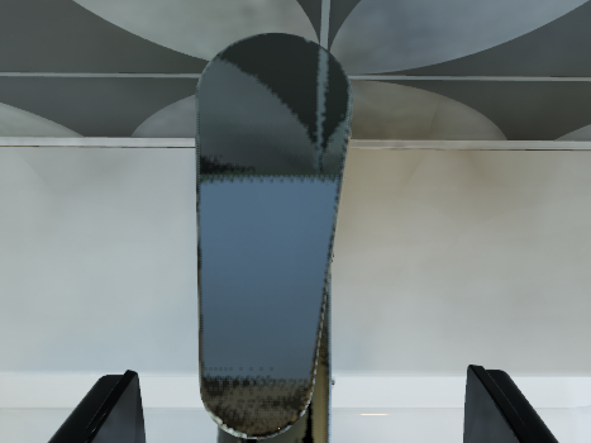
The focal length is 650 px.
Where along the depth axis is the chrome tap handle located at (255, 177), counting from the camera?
around 7.1 inches
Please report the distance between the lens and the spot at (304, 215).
around 6.9 inches
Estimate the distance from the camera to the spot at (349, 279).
around 12.8 inches
